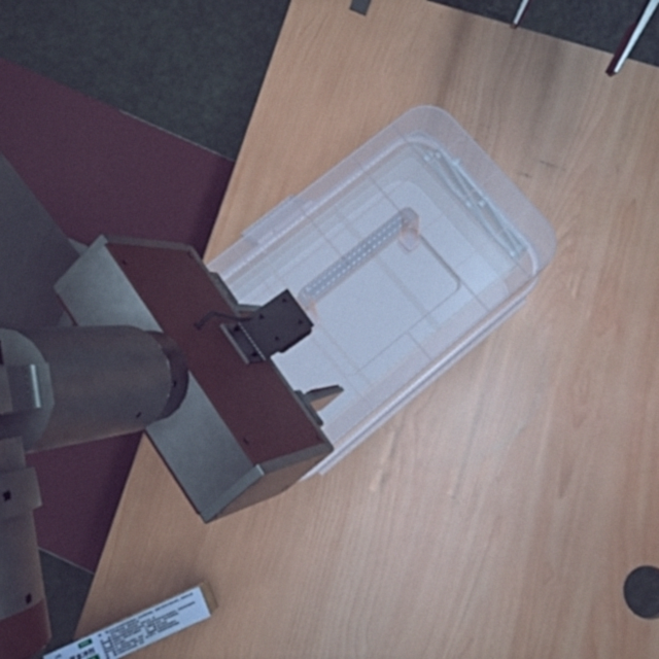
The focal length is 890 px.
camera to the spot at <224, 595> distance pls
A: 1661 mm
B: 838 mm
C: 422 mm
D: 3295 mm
B
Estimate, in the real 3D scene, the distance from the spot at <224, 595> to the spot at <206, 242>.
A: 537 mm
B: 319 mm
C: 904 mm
A
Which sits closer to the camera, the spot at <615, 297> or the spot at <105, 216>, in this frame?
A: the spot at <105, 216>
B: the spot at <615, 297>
B
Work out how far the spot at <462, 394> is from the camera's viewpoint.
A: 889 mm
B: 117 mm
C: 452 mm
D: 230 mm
A
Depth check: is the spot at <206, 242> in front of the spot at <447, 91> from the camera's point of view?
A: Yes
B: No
B
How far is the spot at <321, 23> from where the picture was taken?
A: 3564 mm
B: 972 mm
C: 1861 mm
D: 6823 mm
B
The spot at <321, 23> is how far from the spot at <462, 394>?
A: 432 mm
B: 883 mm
A
